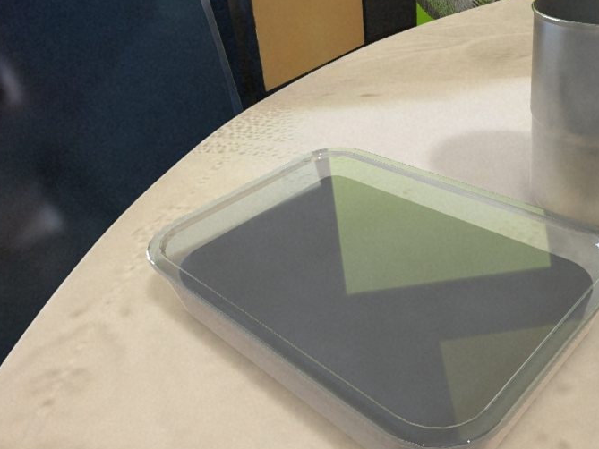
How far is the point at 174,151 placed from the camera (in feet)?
2.443

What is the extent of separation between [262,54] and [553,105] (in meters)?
1.509

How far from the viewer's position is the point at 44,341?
0.211m

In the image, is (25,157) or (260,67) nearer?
(25,157)

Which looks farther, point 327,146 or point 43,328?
point 327,146

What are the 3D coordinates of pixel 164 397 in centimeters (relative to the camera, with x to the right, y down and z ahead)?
(-4.2, 5.4, 18.0)

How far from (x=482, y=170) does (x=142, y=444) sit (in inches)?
7.69

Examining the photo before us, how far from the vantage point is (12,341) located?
0.615 meters

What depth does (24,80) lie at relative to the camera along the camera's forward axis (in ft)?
1.985

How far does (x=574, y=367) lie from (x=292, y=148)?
7.81 inches

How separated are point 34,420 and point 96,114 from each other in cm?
54.5

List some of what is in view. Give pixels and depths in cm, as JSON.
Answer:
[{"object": "plastic box", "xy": [468, 287], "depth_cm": 16.3}]

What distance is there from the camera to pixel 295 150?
31.9 cm

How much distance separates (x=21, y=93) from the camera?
605 mm

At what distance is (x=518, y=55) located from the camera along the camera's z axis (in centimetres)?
41.2

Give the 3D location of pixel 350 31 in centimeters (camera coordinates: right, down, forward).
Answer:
(17.6, -66.1, 191.1)

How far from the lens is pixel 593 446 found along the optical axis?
0.470ft

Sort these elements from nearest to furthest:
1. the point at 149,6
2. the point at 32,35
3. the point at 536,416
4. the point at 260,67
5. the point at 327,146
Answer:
the point at 536,416
the point at 327,146
the point at 32,35
the point at 149,6
the point at 260,67
